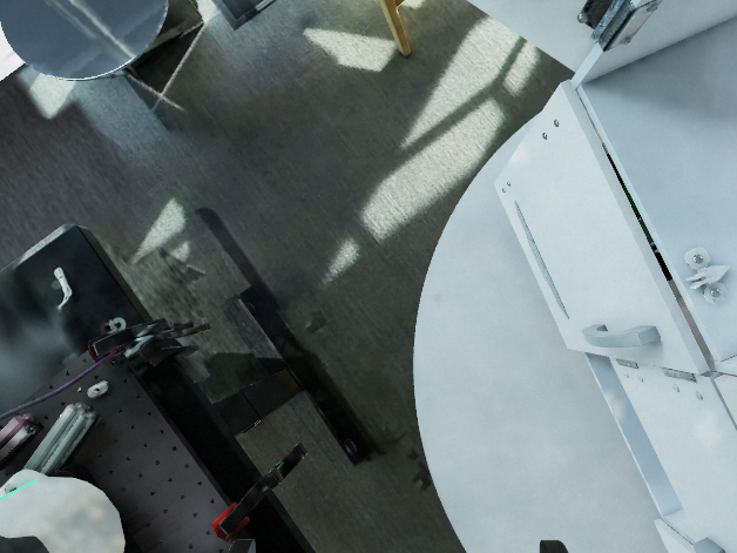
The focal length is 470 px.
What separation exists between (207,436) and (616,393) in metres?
0.531

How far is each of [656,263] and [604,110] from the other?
127mm

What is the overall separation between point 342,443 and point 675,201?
116.5 cm

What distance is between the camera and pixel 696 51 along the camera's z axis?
36.3 cm

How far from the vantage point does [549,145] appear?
1.444 feet

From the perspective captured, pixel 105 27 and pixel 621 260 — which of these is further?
pixel 105 27

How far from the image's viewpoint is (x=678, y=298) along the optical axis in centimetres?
62.2

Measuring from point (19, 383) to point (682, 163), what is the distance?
29.67 inches

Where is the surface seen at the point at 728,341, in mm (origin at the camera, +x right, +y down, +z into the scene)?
(269, 48, 343)

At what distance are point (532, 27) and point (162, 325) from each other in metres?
0.493

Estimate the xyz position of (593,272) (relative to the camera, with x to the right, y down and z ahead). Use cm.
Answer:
(22.4, -0.4, 46.1)

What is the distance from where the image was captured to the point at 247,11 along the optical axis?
1.581 meters

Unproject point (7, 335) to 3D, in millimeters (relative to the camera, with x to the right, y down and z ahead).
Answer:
(-453, 74, 606)

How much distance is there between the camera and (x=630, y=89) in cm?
36.5

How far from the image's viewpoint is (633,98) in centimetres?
36.4

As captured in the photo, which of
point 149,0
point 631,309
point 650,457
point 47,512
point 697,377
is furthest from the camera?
point 149,0

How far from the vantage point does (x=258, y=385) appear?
1.101 m

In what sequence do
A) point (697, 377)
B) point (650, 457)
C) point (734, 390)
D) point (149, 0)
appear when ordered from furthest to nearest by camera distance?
point (149, 0) > point (650, 457) > point (697, 377) > point (734, 390)

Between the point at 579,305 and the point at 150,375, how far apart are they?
0.522m

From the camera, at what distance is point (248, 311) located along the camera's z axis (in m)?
1.411

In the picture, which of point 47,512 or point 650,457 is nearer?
point 47,512

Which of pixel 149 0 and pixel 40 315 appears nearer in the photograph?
pixel 40 315

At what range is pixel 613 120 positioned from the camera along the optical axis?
364mm
